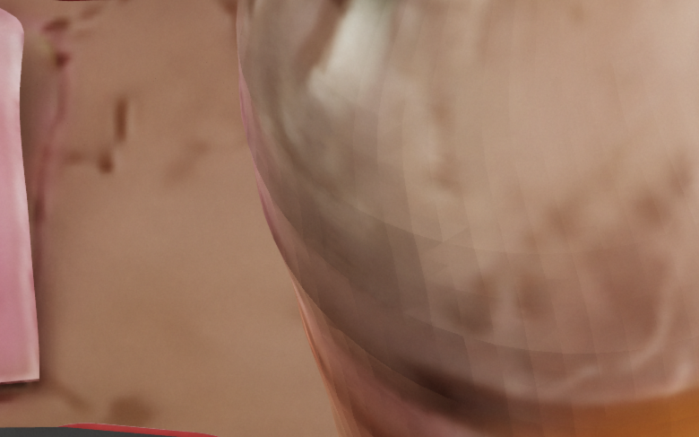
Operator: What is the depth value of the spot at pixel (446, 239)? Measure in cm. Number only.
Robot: 42.4
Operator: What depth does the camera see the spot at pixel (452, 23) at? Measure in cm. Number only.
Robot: 41.2
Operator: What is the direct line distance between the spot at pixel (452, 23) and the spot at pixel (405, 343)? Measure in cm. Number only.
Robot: 4.8
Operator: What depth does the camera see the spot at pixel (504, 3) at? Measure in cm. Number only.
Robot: 41.0
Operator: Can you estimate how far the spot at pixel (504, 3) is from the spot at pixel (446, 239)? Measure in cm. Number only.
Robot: 3.0
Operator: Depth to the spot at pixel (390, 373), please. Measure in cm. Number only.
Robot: 45.2
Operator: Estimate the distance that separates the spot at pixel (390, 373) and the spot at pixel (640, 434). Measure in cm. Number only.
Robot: 3.1
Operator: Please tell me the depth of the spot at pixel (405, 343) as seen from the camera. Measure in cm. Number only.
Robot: 44.2
